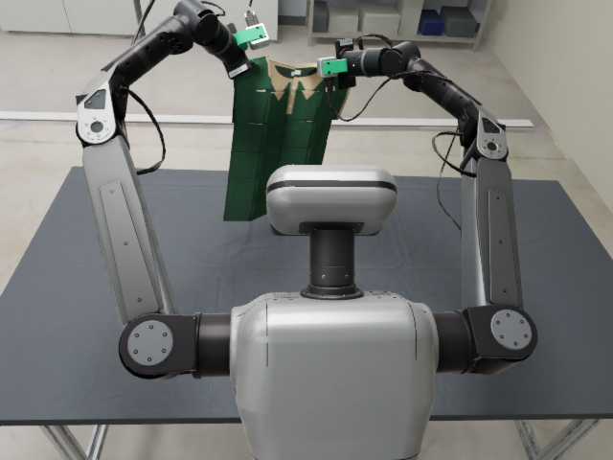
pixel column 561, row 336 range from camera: 1.29 m
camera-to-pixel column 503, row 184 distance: 0.85 m
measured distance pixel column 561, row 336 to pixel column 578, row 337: 0.05 m
